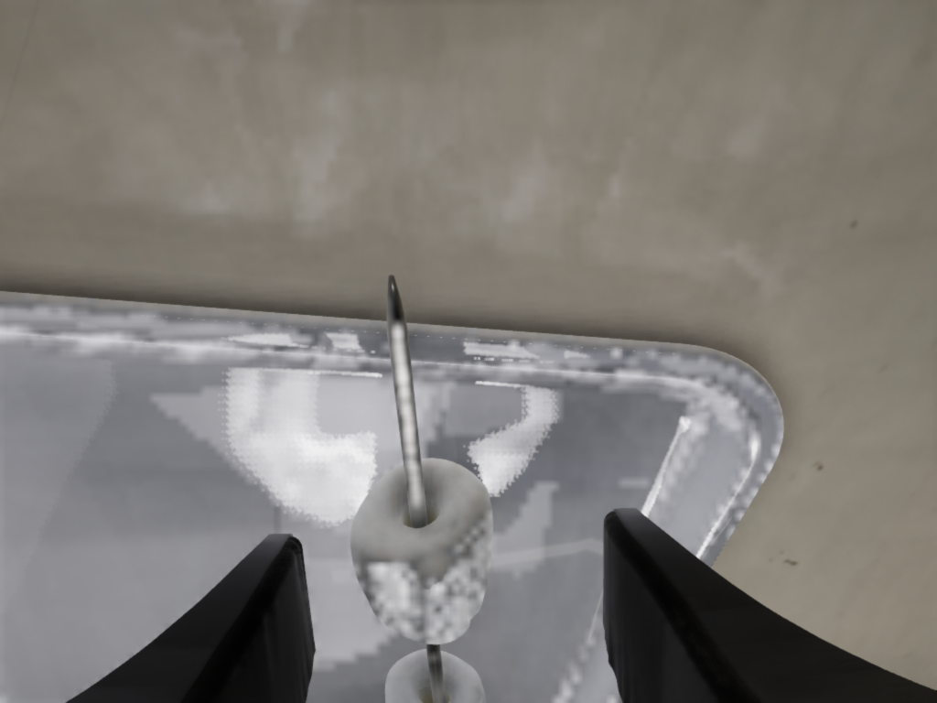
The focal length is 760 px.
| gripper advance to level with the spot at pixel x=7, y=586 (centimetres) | 5 |
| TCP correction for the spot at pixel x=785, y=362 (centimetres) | right: 7, up: 2 |
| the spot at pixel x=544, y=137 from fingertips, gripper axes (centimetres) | right: 2, up: 7, forward: 2 |
